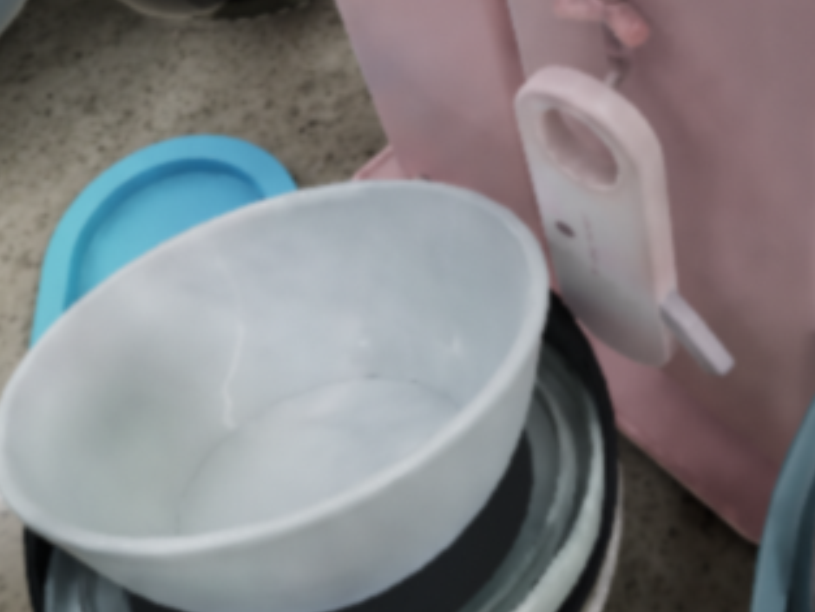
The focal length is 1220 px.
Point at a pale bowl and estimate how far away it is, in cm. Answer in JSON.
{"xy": [303, 389], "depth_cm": 38.7}
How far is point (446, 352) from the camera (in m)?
0.37
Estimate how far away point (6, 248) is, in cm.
52.7
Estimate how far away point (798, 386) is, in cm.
32.4
